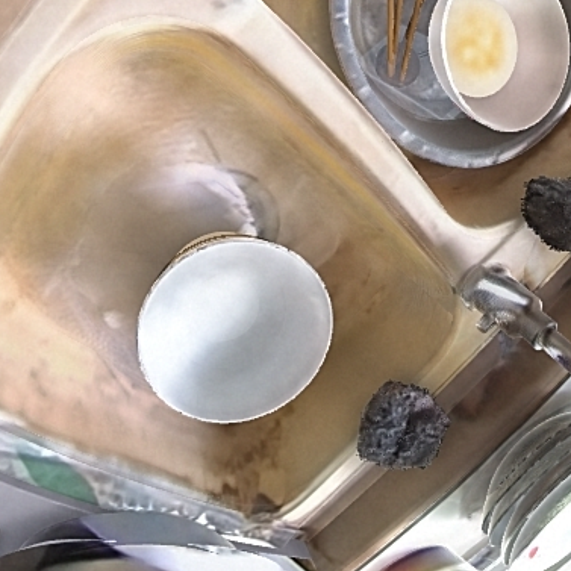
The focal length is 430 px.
Prompt: Work out how far the spot at pixel (29, 299) is from the camera's viewpoint. (Unit: millimeters) Answer in JSON.
Response: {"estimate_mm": 364}

Prompt: depth of the white bowl at (517, 81)
(Unit: millimeters) Answer in JSON.
Response: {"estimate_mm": 355}

Prompt: Who is nearer to the camera, the spot at pixel (187, 158) or the spot at pixel (230, 567)? Answer in JSON.
Response: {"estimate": "spot at pixel (230, 567)"}

Prompt: How far does the spot at pixel (279, 247) lie from the point of view of this shot? (Unit: millimeters) Answer in JSON.
Response: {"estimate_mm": 318}

Prompt: Which of the spot at pixel (427, 439) and the spot at pixel (555, 514) is at the front, depth-wise? Answer in JSON.
Response: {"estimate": "spot at pixel (555, 514)"}

Prompt: Please report the distance between the lens and the spot at pixel (542, 18). (Unit: millimeters) Answer in JSON.
Response: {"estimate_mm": 309}

